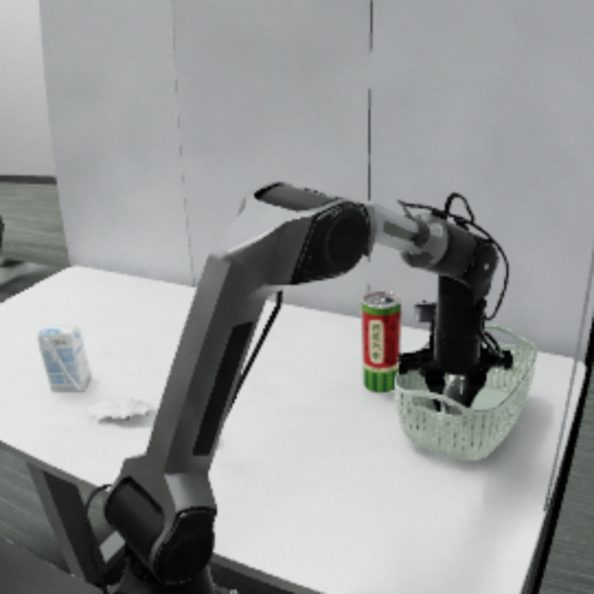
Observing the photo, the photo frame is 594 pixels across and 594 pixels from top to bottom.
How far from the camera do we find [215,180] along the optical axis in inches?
49.12

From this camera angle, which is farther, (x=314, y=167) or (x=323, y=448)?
(x=314, y=167)

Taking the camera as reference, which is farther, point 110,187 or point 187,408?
point 110,187

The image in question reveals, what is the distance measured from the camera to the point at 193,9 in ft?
3.70

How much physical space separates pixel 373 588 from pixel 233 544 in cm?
17.0

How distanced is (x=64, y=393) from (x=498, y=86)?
2.726 ft

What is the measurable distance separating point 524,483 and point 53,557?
1418 millimetres

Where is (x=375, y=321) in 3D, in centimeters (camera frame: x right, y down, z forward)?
(11.0, 3.4, 91.0)

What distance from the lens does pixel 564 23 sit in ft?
2.72

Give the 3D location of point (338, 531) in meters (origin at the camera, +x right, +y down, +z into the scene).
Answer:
(0.043, 0.265, 0.710)

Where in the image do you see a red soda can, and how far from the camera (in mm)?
(373,367), 943 mm

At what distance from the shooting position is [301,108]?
1.10 m

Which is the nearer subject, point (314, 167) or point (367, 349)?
point (367, 349)

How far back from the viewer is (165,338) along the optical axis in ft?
3.86

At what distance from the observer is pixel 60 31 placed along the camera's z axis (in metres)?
1.31

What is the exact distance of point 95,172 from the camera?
1407 mm

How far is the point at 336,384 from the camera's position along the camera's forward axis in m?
1.00

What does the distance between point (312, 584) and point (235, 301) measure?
0.33 metres
